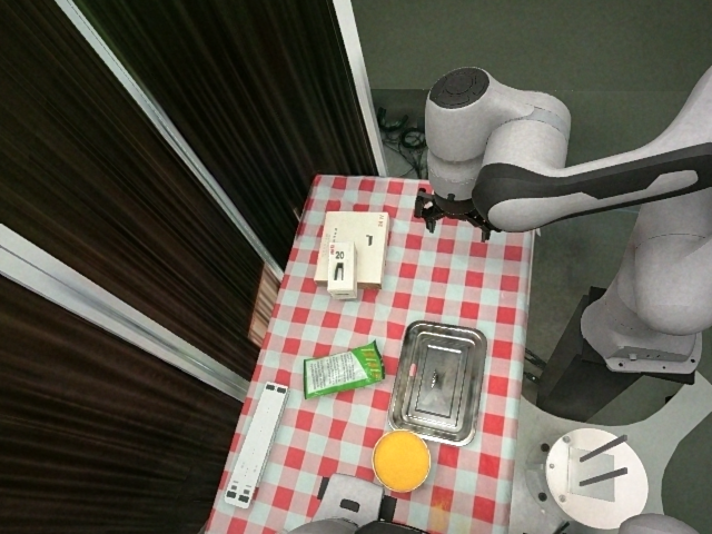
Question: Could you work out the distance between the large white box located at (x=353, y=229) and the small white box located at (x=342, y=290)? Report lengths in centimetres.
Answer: 19.6cm

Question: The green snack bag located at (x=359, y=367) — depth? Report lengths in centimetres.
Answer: 106.4cm

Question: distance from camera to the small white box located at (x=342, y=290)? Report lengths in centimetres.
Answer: 110.7cm

